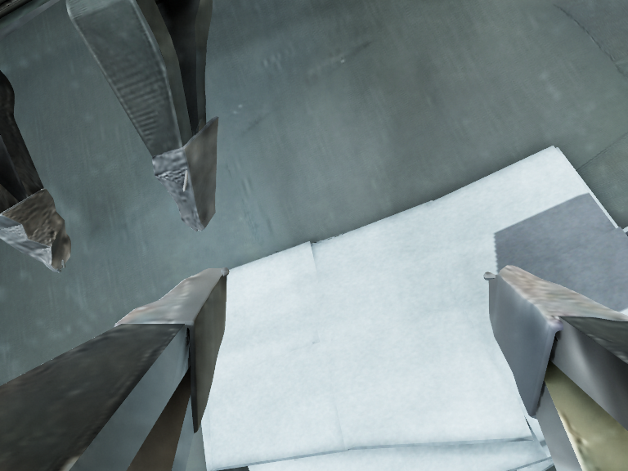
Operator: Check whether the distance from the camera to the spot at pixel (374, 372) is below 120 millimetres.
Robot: No.
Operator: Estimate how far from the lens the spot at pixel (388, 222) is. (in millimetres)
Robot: The spot at pixel (388, 222) sits about 333 millimetres away.
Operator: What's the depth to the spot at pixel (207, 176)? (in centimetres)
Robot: That's 17.9 centimetres.
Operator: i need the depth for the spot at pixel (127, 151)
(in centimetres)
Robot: Maybe 42.8 centimetres.
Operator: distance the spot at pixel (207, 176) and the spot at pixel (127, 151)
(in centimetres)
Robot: Around 27.6 centimetres, point to point.
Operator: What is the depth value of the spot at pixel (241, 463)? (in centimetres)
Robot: Estimated at 30.8 centimetres.
